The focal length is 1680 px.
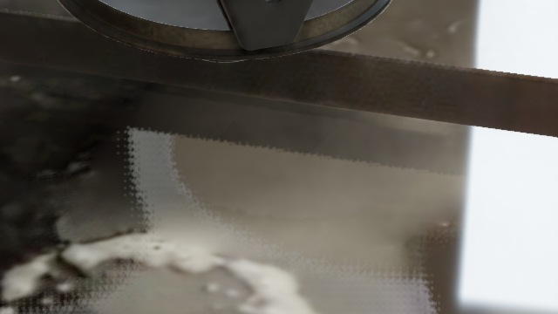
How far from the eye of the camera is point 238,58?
44.7 cm

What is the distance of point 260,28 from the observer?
0.442 meters

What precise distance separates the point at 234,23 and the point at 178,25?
3.0 centimetres

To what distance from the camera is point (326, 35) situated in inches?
17.93

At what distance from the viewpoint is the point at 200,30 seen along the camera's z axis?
1.463 feet

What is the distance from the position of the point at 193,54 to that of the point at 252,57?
0.052 ft

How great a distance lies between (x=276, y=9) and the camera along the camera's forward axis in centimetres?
44.0

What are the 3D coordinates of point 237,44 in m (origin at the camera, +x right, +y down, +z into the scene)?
(-0.011, -0.030, 0.448)

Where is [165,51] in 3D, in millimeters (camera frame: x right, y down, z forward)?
(-30, -28, 448)

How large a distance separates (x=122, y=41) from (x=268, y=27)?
41mm

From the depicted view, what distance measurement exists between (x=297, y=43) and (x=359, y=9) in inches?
0.89

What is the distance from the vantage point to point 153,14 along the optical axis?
1.537 feet

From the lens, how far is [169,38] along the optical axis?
17.68 inches

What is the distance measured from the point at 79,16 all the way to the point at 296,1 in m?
0.062

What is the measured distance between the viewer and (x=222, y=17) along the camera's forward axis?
1.542ft

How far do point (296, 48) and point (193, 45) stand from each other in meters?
0.027

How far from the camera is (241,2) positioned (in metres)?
0.434

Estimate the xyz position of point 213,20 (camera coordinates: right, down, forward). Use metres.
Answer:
(-0.018, -0.038, 0.468)
